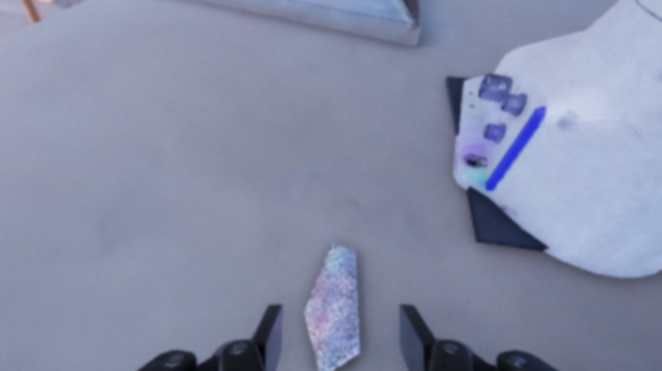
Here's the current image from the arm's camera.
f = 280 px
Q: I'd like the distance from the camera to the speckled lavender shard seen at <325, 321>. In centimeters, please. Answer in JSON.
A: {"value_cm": 16.8}
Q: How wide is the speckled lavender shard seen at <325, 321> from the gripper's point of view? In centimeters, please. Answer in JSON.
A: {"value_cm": 3.3}
